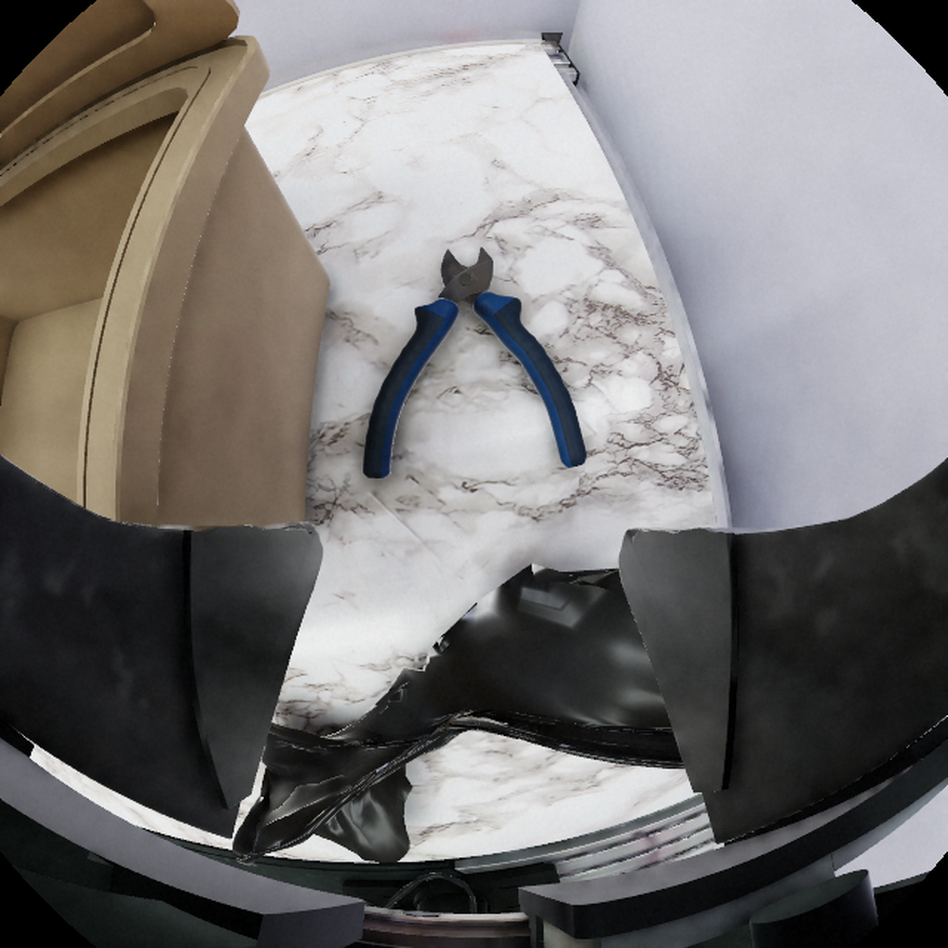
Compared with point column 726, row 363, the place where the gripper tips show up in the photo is lower.
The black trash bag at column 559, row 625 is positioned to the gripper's right.
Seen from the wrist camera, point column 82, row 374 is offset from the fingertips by 13 in left.
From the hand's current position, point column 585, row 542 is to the right.
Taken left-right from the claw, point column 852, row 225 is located 7 in right.
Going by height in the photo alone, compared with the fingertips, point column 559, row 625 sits lower.
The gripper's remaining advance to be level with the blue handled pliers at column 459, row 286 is 7 in.
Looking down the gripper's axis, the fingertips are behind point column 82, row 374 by 7 in.
